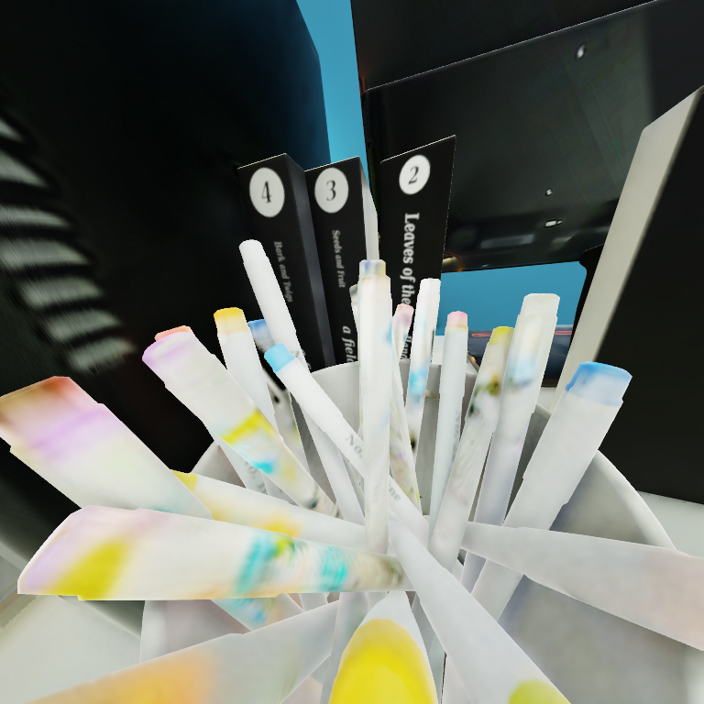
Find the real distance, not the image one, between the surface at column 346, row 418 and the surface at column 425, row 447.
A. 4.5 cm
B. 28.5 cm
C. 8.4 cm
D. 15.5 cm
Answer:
A
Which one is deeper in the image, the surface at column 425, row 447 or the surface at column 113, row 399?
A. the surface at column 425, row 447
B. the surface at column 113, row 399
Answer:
A
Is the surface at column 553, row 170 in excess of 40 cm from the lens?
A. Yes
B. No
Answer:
B
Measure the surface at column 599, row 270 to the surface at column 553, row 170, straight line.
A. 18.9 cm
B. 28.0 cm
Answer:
A
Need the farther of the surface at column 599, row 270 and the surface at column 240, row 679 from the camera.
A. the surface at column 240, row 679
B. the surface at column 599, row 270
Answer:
B
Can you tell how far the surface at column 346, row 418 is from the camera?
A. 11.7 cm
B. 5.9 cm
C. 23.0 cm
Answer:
A
